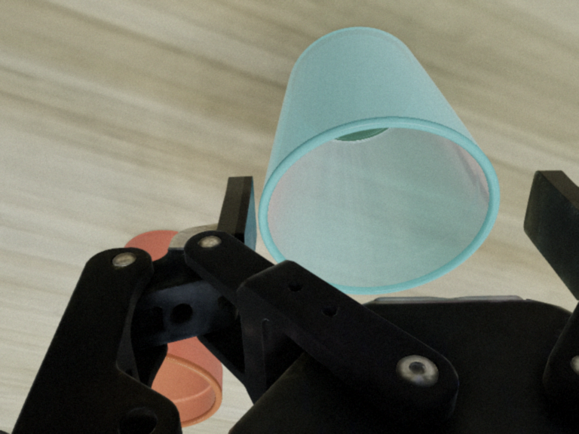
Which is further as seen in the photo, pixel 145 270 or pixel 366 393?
pixel 145 270

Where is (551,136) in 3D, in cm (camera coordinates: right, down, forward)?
(12.4, -3.8, 23.9)

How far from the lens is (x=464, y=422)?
7.3cm

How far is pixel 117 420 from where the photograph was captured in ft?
0.238

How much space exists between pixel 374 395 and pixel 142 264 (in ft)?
0.188

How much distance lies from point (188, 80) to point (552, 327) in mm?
175

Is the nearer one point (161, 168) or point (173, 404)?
point (173, 404)

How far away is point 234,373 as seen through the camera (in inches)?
4.41

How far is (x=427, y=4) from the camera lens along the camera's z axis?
196 millimetres

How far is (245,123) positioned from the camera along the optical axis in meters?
0.233

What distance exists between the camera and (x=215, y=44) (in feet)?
0.679

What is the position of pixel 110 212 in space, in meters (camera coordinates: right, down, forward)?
(-0.096, -0.002, 0.272)

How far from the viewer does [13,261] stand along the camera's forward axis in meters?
0.299

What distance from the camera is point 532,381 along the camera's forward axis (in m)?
0.079

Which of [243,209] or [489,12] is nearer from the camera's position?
[243,209]

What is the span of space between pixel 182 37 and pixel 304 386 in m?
0.167

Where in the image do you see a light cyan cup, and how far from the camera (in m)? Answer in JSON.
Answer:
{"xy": [388, 169], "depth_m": 0.219}

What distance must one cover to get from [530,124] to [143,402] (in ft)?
0.718
